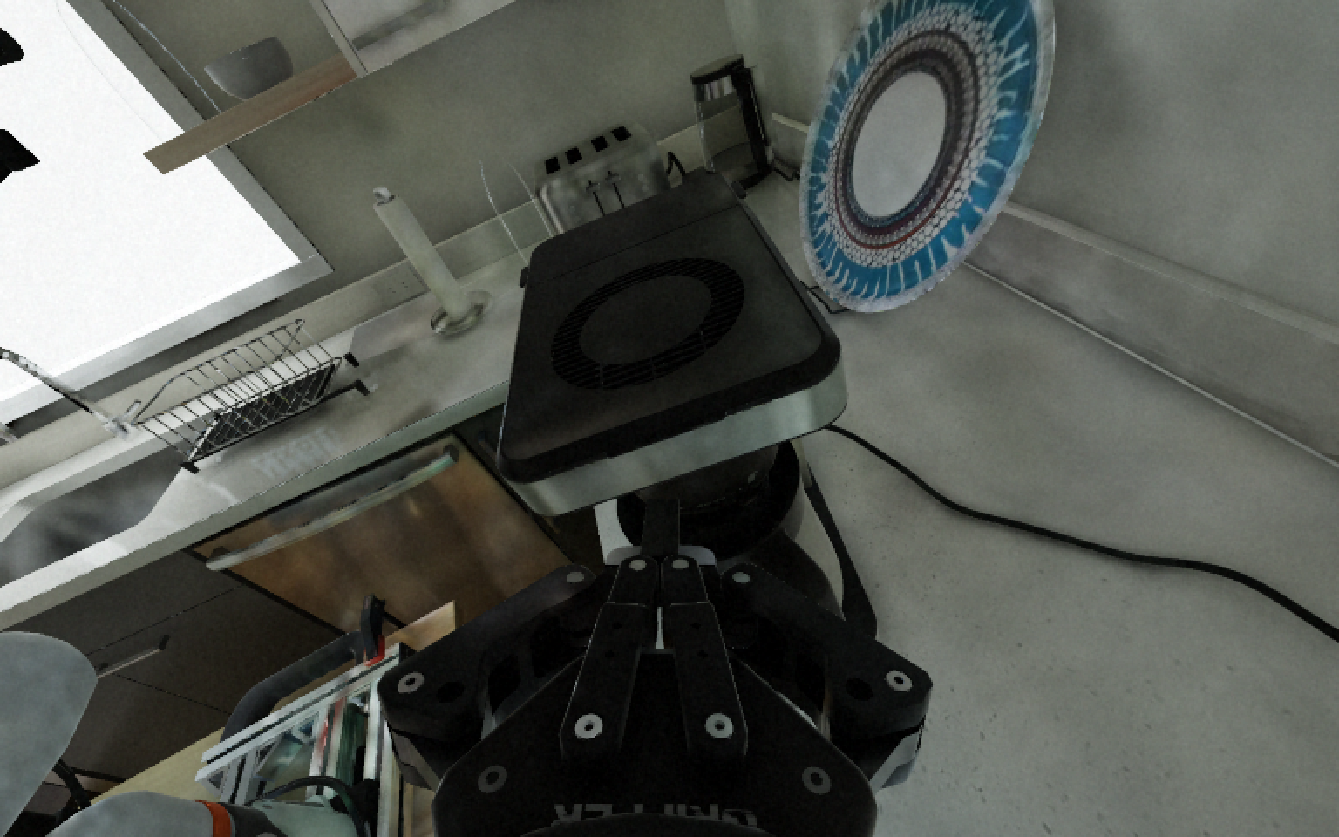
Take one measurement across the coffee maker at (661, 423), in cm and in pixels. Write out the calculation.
True size ≈ 16.3 cm
Edge pixels: (498, 445), (847, 400)
Size in pixels = √((847 - 498)² + (445 - 400)²) = 352 px
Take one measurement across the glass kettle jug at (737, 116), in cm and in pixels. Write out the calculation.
True size ≈ 17.1 cm
Edge pixels: (697, 126), (770, 109)
Size in pixels = √((770 - 697)² + (126 - 109)²) = 75 px
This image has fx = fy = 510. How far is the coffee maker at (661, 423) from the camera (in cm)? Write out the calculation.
Depth = focal length × true size / size in pixels = 510 × 16.3 / 352 = 23.6 cm
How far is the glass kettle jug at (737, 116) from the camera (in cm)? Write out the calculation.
Depth = focal length × true size / size in pixels = 510 × 17.1 / 75 = 116.3 cm
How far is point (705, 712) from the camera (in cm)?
10.2
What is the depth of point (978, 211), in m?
0.567
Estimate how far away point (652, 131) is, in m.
1.379
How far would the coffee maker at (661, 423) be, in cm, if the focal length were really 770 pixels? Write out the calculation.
Depth = focal length × true size / size in pixels = 770 × 16.3 / 352 = 35.7 cm
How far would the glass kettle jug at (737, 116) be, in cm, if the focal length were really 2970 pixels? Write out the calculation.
Depth = focal length × true size / size in pixels = 2970 × 17.1 / 75 = 677.2 cm
